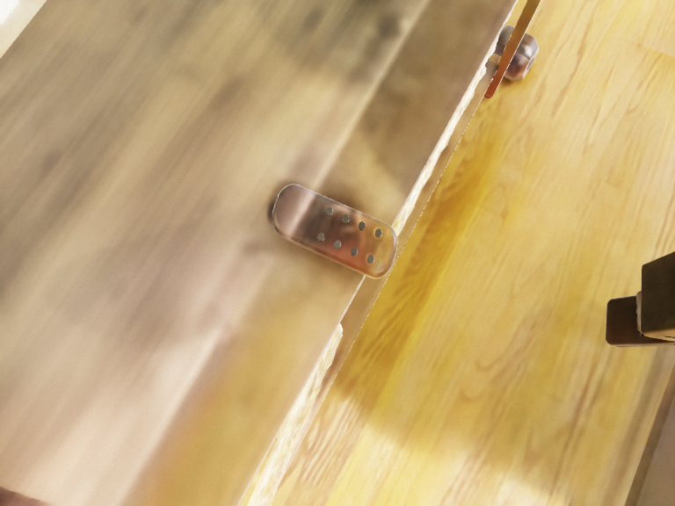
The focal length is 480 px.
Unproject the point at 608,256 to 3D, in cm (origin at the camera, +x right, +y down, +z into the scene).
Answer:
(42.3, 0.6, 75.7)

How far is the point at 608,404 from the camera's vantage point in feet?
2.319

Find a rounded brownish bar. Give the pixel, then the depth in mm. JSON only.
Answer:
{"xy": [321, 229], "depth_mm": 314}

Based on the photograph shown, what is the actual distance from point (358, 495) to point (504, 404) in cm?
25.0

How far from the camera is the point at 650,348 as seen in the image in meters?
0.722

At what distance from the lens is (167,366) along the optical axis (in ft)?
1.038

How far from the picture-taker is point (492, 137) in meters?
0.814

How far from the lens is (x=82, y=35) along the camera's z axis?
37.7 cm

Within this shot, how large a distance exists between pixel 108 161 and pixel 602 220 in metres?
0.722

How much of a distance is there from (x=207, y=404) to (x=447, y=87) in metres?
0.278

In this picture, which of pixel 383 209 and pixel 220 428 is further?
pixel 383 209

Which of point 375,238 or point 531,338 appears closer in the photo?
point 375,238

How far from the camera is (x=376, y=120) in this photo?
0.353 meters

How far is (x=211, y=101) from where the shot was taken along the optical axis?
36.1 cm

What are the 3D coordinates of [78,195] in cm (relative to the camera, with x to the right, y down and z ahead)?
(-18.5, -4.1, 34.6)

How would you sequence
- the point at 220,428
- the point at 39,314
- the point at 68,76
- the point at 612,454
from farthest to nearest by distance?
the point at 612,454 → the point at 68,76 → the point at 39,314 → the point at 220,428

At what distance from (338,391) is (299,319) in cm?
44.2

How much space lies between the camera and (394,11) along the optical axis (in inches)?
14.74
